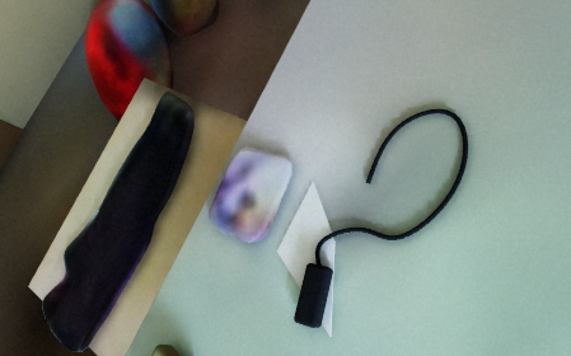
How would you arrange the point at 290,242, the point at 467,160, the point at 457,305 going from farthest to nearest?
the point at 290,242 > the point at 467,160 > the point at 457,305

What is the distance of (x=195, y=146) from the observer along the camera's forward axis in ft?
3.035

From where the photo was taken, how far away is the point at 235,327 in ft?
1.732

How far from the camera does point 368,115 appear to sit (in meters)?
0.539

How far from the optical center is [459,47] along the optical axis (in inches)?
19.90

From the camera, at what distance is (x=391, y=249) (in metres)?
0.461

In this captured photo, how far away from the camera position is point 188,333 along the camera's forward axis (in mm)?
561

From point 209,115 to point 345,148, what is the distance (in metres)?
0.487

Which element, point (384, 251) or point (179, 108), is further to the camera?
point (179, 108)

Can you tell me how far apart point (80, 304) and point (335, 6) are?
81.1cm

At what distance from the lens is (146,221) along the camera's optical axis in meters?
0.886

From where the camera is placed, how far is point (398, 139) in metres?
0.504

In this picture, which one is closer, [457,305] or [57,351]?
[457,305]

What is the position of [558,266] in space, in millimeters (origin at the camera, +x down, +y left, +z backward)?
(84, -261, -376)

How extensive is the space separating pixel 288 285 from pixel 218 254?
125 mm

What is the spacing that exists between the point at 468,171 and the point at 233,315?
34.6 cm

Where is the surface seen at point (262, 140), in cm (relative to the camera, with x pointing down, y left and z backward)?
(-5.7, 3.5, -61.6)
